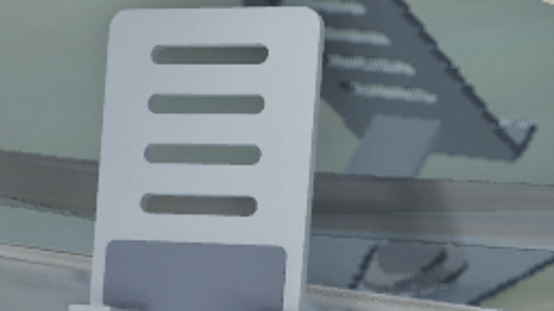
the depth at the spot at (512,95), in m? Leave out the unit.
0.445
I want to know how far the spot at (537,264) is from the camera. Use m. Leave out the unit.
0.460
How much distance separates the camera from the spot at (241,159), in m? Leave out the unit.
0.512
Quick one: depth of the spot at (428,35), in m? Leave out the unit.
0.454
